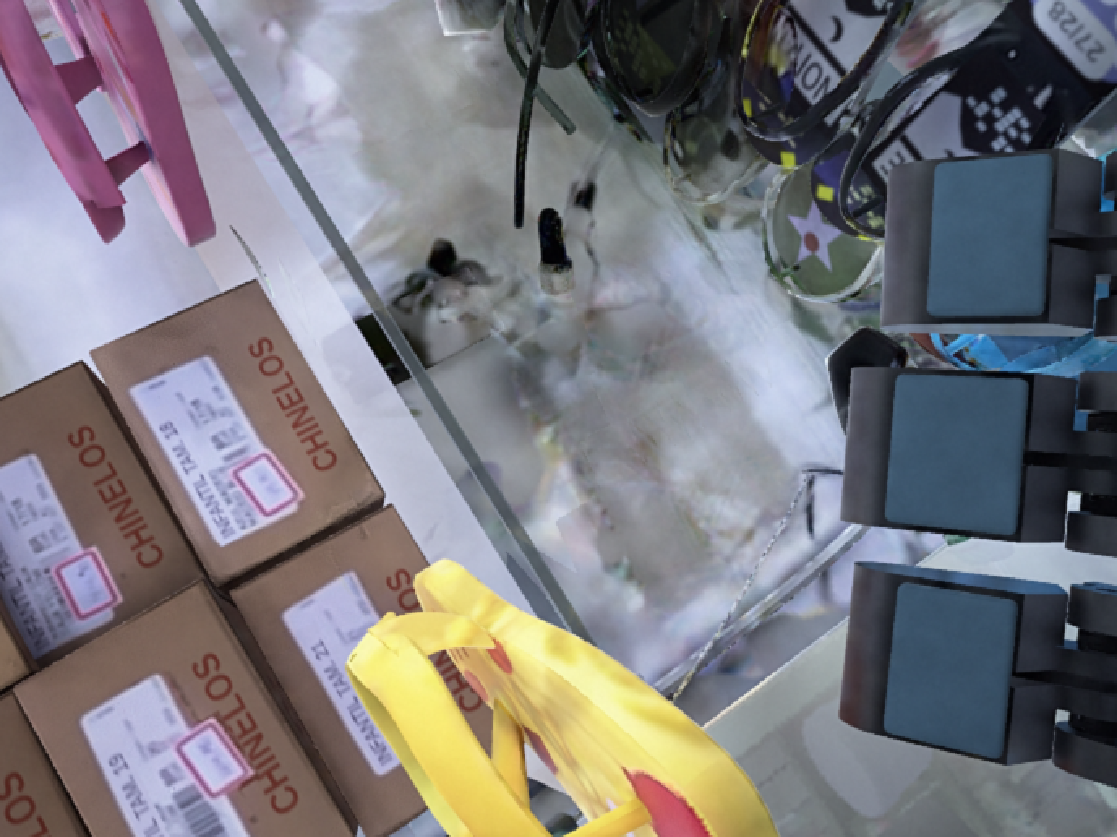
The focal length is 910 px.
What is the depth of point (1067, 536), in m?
0.135
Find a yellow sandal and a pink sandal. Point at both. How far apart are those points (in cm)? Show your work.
Yellow sandal: at (566, 696), depth ≈ 16.3 cm
Pink sandal: at (60, 128), depth ≈ 26.2 cm
Offset in the image plane ≈ 20.1 cm
Depth offset = 26.2 − 16.3 = 9.9 cm
Distance = √(offset in the image plane² + depth offset²) = √(20.1² + 9.9²) = 22.4 cm
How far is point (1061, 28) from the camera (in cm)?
31.9
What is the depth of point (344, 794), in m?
0.290
